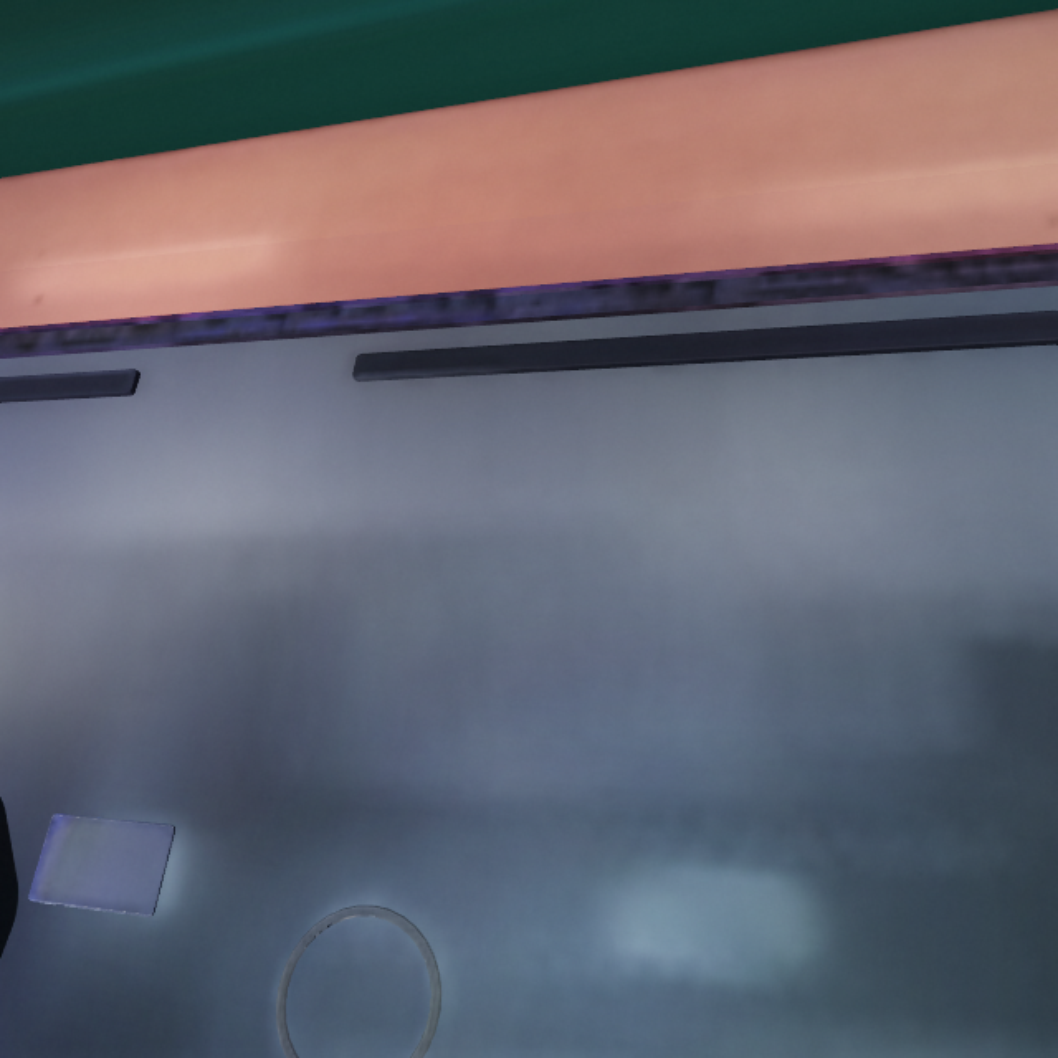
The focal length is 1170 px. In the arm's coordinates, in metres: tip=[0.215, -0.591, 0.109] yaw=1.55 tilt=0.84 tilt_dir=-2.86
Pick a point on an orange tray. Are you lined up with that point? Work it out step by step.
Orange tray: pixel (880, 91)
Going straight down, the gripper lands at: (759, 946)
Offset right in the image ≈ 0.029 m
Offset up in the image ≈ 0.128 m
Image right, in the arm's axes = (cos(yaw), sin(yaw)) = (cos(1.55), sin(1.55)) = (0.021, 1.000)
Image up, in the arm's axes = (-sin(yaw), cos(yaw)) = (-1.000, 0.021)
Move = offset right · image right + offset up · image up = 0.029 · (0.021, 1.000) + 0.128 · (-1.000, 0.021) = (-0.127, 0.032) m
New position = tip + move = (0.215, -0.591) + (-0.127, 0.032) = (0.088, -0.559) m
Distance to move = √((-0.127)² + 0.032²) = 0.131 m
Lined up (within 0.02 m)? 0.131 ≥ 0.02, so no
